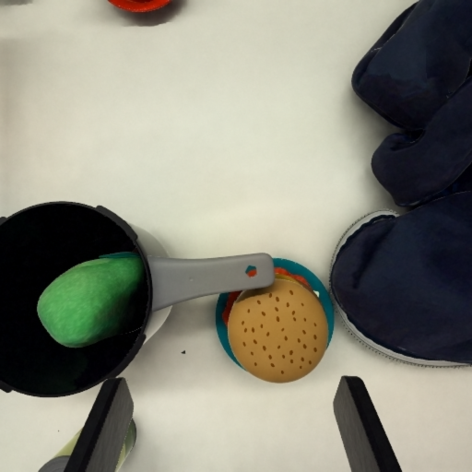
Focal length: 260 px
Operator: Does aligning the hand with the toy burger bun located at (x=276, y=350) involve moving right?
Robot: Yes
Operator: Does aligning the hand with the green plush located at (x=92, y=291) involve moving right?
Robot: No
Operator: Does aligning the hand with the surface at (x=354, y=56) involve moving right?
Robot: Yes
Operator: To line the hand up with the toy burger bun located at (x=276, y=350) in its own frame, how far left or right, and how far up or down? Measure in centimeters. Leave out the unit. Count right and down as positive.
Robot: [2.6, 4.5]
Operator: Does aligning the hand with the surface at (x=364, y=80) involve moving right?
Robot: Yes
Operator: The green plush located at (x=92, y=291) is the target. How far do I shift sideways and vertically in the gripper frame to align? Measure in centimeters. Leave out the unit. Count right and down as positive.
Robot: [-9.7, 2.4]
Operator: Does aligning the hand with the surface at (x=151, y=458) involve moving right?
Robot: No
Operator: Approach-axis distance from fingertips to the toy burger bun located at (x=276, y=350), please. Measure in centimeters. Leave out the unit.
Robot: 4.1
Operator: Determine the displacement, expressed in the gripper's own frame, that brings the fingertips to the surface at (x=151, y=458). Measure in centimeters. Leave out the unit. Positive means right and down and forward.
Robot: [-7.1, 17.8, 3.5]
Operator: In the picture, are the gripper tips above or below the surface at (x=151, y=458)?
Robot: Above
